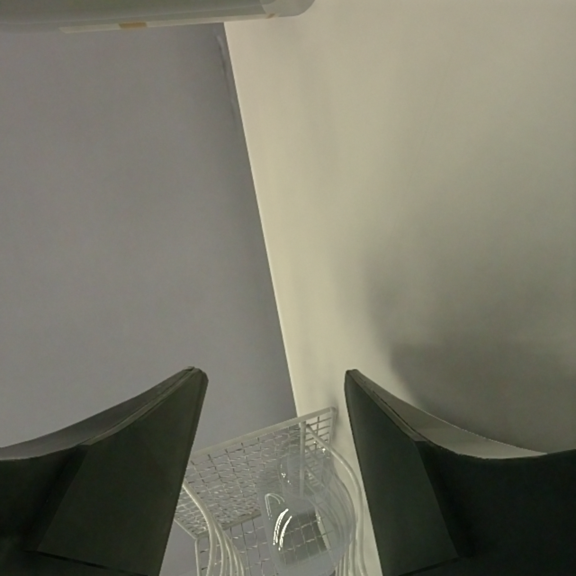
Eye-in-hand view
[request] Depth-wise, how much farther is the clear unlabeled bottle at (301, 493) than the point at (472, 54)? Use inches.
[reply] 3.0 in
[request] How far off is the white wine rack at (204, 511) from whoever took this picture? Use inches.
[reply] 7.9 in
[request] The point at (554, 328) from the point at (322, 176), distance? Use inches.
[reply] 5.1 in
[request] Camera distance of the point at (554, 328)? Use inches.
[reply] 2.7 in
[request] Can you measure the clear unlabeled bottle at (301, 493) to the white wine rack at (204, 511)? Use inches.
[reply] 3.6 in
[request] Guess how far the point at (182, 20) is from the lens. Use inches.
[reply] 4.9 in
